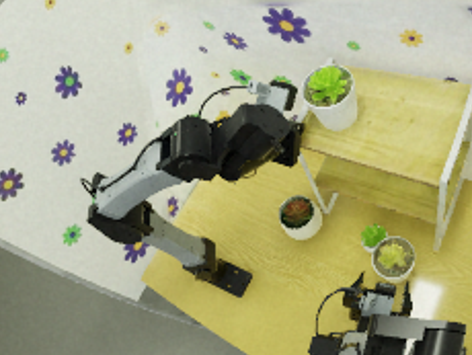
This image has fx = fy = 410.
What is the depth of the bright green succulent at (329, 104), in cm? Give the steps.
True span ≈ 11.0 cm
Endpoints: (329, 65), (329, 129)
Span in pixels = 129 - 65 = 64 px
Distance from the camera = focal length × true span / span in pixels = 410 × 11.0 / 64 = 70.5 cm
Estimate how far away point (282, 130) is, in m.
0.536
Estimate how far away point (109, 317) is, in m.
1.947
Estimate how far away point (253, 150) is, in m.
0.546
